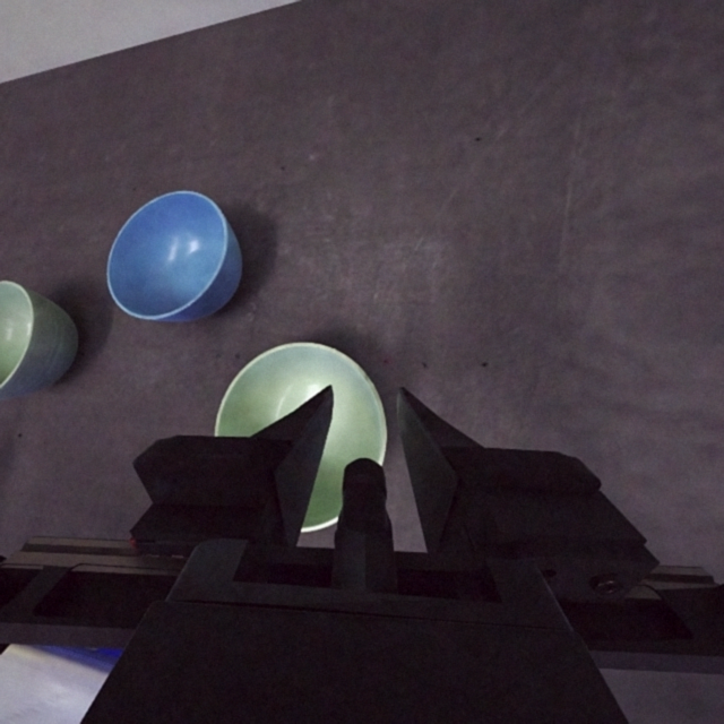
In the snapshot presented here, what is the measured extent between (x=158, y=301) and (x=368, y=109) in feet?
1.081

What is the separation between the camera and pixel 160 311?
25.7 cm

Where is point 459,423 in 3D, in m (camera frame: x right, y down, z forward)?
(0.085, 0.053, 0.210)

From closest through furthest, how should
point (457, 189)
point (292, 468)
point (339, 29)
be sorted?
point (292, 468) < point (457, 189) < point (339, 29)

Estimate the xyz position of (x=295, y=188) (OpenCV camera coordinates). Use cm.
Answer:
(-7.8, -20.5, 28.7)

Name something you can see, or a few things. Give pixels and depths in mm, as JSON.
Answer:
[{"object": "blue bowl", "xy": [194, 282], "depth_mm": 285}]

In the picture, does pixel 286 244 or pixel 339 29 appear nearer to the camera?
pixel 286 244

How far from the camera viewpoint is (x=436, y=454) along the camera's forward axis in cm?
7.9

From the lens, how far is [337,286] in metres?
0.255

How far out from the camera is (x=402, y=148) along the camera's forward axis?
27.1 cm

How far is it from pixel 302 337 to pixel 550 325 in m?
0.229

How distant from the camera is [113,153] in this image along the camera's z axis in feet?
1.176

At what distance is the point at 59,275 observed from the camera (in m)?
0.333

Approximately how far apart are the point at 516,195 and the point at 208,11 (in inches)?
21.08

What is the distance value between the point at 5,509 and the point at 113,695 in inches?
18.96

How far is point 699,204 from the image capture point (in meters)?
0.208

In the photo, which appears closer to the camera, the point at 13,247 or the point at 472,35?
the point at 472,35

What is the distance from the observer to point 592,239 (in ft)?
0.715
